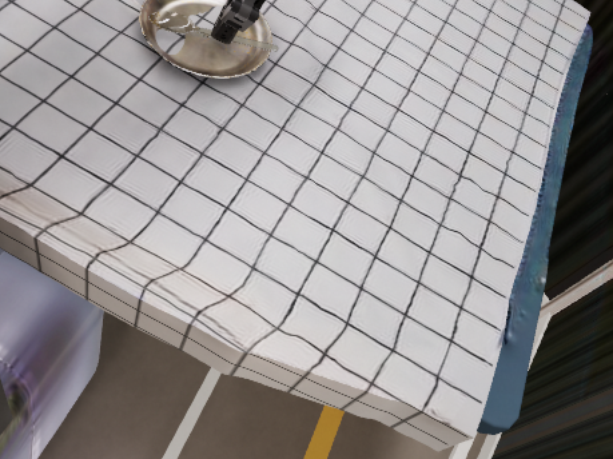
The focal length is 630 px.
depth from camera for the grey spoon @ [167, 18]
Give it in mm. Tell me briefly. 665 millimetres.
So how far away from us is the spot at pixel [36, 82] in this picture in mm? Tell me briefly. Roughly 590 millimetres.
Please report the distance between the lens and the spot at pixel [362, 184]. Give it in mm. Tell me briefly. 642 millimetres, roughly.
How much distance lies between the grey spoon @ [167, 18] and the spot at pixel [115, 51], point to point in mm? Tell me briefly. I get 72 millimetres.
